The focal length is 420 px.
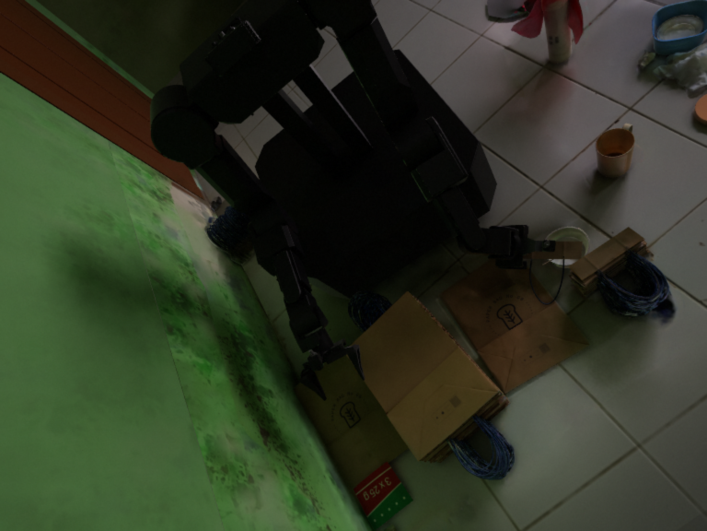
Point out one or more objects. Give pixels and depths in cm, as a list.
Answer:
- white tube [555, 24]: 119.1 cm
- brown paper bag [515, 312]: 109.7 cm
- peach mug [615, 159]: 103.2 cm
- red green packet [375, 491]: 109.1 cm
- white crumpled tissues [678, 63]: 109.4 cm

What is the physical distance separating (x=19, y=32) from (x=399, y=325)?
5.882ft

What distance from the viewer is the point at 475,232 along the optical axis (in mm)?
940

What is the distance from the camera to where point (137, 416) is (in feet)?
2.451

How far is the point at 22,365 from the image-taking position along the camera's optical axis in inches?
25.39

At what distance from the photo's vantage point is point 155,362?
88.1 cm

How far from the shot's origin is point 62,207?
1013 mm

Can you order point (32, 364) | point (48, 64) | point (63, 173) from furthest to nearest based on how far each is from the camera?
point (48, 64)
point (63, 173)
point (32, 364)

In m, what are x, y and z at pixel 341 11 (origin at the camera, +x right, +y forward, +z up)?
(-0.021, 0.753, 0.453)

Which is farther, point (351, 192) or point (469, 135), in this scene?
point (351, 192)

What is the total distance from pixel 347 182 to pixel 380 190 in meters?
0.120

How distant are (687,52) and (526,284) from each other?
2.458ft

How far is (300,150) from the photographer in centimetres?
136.9

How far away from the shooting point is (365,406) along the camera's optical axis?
3.882ft

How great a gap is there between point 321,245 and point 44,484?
0.780 m

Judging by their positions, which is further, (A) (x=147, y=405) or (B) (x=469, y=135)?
(B) (x=469, y=135)

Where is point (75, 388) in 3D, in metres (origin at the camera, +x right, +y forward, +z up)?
(-0.454, 0.688, -0.200)

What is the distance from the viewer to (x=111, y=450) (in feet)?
2.168
